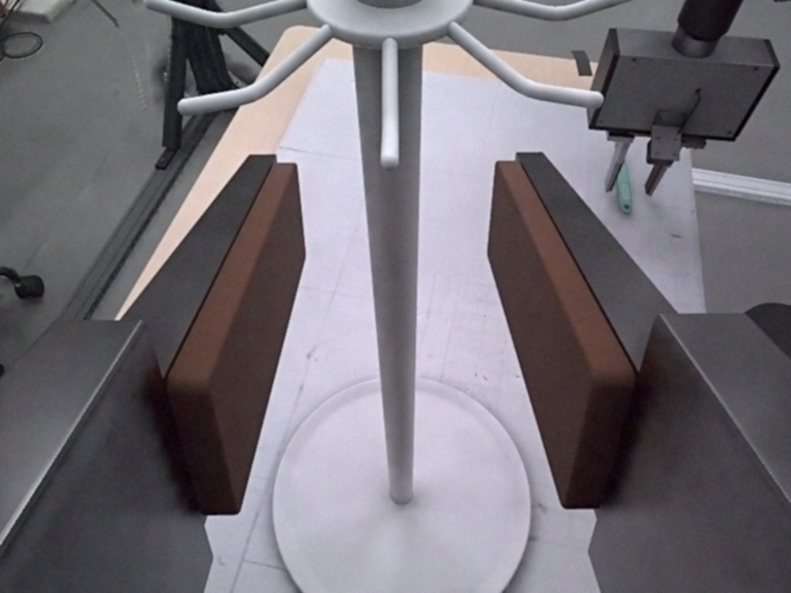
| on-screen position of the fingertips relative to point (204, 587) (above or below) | Above. |
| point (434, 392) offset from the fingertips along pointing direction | 12 inches. |
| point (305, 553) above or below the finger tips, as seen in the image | Below. |
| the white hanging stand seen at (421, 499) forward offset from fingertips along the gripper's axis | 9 inches. |
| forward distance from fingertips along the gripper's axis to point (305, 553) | 8 inches. |
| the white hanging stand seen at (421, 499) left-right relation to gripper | Right. |
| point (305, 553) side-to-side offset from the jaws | Left: 3 inches. |
